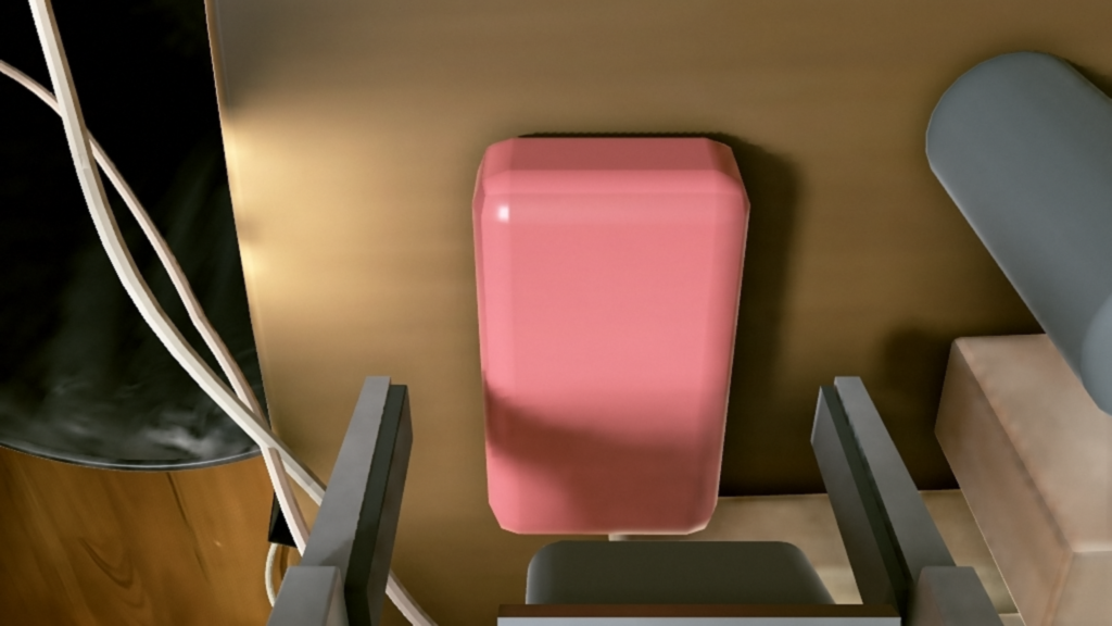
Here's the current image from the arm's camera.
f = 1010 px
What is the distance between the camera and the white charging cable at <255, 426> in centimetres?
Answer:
20.7 cm
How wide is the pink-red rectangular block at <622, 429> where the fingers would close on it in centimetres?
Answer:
4.3 cm
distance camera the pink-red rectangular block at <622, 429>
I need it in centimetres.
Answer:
18.2 cm
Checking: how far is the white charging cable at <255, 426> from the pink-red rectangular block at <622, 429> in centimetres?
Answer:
7.8 cm
